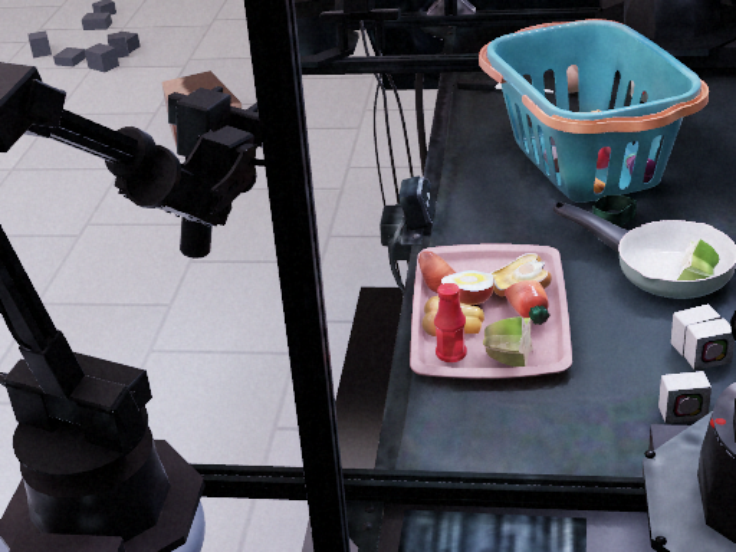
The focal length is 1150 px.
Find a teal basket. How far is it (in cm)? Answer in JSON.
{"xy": [528, 48], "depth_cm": 140.5}
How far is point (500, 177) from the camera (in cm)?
136.8
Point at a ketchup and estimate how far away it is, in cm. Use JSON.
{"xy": [447, 329], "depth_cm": 105.0}
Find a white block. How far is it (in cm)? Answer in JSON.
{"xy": [679, 401], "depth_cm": 97.2}
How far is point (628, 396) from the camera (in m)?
1.02
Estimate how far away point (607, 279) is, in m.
1.17
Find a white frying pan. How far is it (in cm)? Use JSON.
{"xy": [663, 247], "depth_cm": 120.5}
